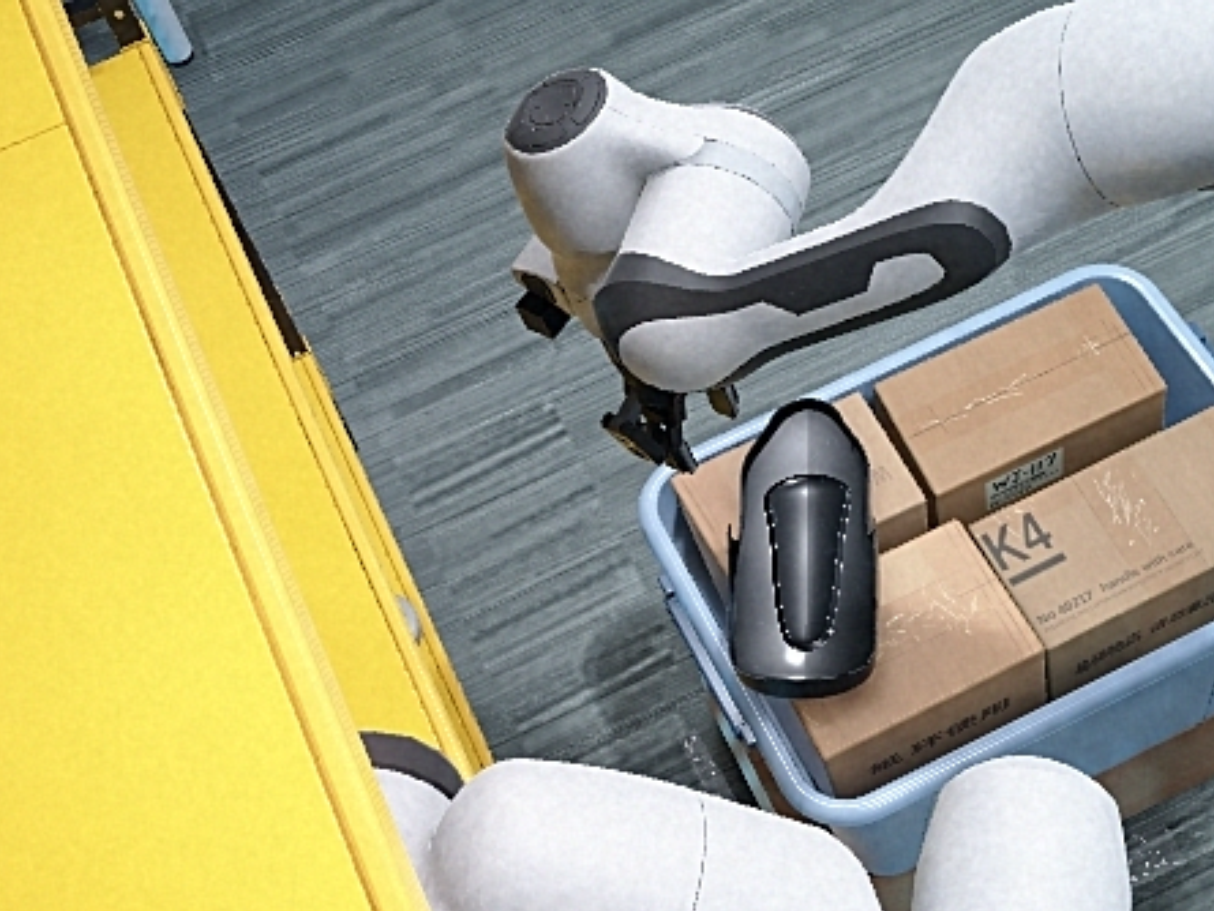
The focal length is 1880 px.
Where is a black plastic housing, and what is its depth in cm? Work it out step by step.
Location: (787, 475)
Endpoints: (729, 549), (877, 549)
Apparent span = 877 - 729 = 148 px
True span ≈ 14.3 cm
Distance = focal length * true span / apparent span = 1880 * 14.3 / 148 = 181.6 cm
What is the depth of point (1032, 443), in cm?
184.1
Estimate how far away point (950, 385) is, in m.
1.89
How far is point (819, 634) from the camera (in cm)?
176.7
